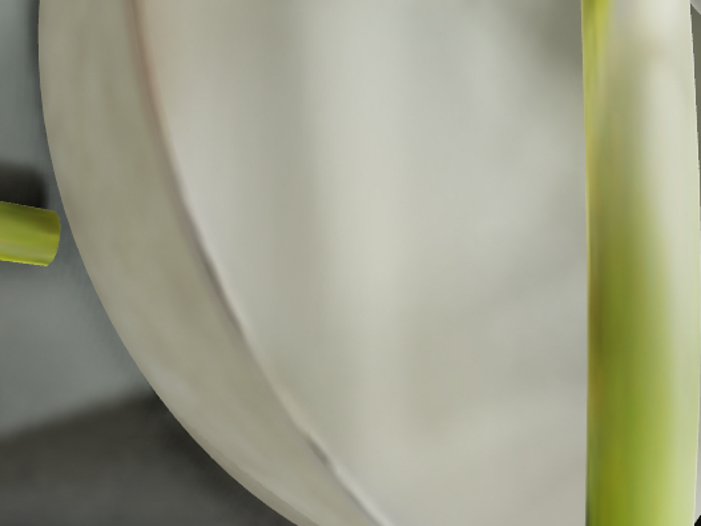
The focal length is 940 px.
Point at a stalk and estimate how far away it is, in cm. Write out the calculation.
Position in the image: (652, 129)
Edges: (586, 287), (700, 287)
Span in pixels = 700 − 586 = 114 px
Actual span ≈ 2.0 cm
Distance from the camera = focal length × actual span ÷ span in pixels = 940 × 2.0 ÷ 114 = 16.5 cm
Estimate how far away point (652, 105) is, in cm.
15.9
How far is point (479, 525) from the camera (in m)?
0.223
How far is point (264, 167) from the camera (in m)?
0.197
